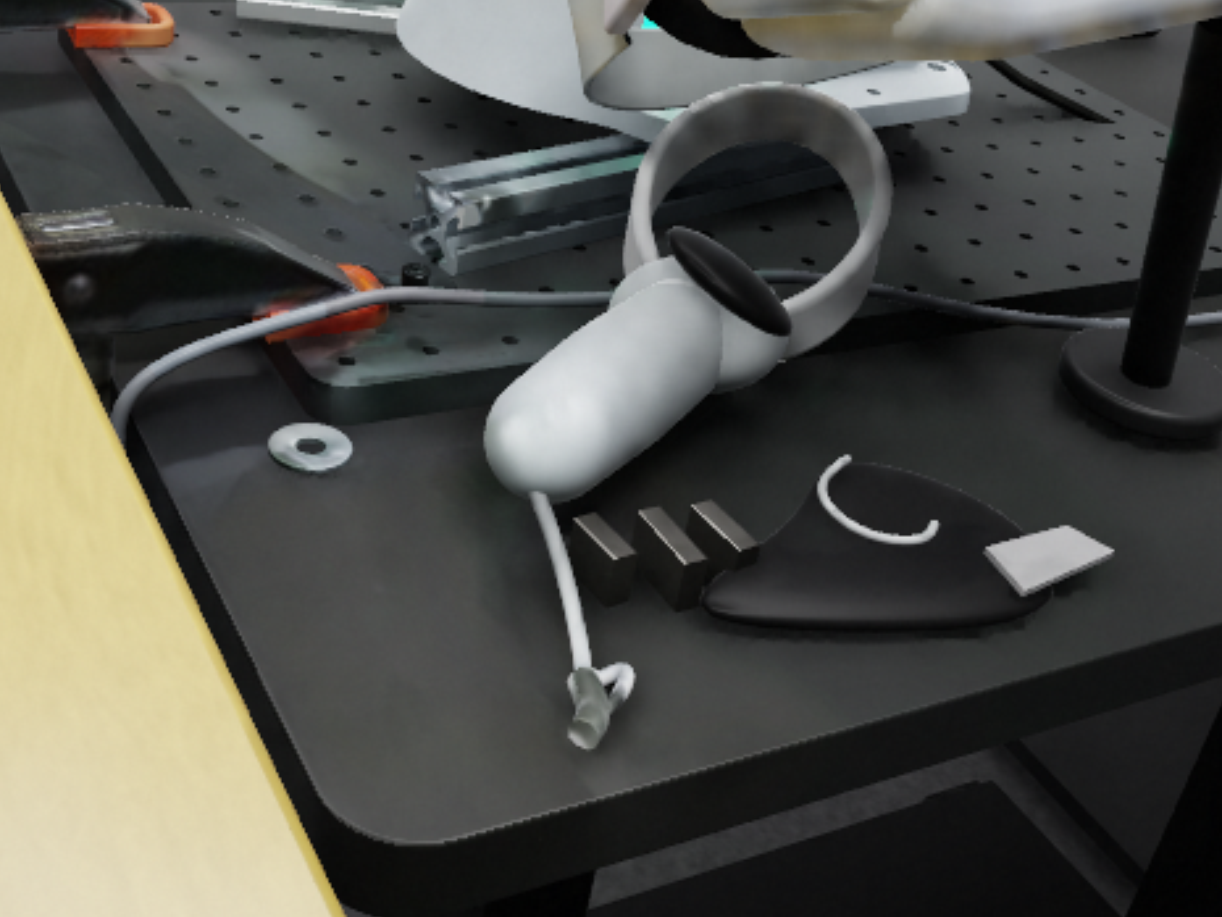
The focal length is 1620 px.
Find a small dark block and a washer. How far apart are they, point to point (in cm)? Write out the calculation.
Small dark block: pixel (592, 542), depth ≈ 38.9 cm
Washer: pixel (290, 440), depth ≈ 42.7 cm
Difference across the image ≈ 8.3 cm
Depth difference = 42.7 - 38.9 = 3.8 cm
Straight-line distance = sqrt(difference across the image^2 + depth difference^2) = sqrt(8.3^2 + 3.8^2) = 9.1 cm
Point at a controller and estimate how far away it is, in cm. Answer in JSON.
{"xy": [563, 453], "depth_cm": 38.6}
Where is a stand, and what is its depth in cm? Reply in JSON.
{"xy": [1147, 361], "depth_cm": 49.9}
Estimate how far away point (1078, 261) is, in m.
0.590
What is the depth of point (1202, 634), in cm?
42.4
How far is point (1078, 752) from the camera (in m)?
1.643
